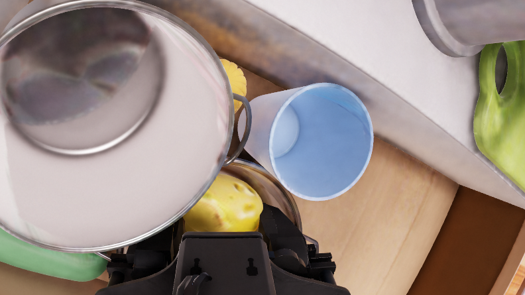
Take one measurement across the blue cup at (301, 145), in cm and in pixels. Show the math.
Physical span ≈ 5.5 cm
Edges: (252, 156), (373, 130)
Span in the image = √((373 - 252)² + (156 - 130)²) = 124 px
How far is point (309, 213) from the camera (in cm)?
21.0
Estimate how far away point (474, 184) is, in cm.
19.5
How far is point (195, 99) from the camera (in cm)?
14.4
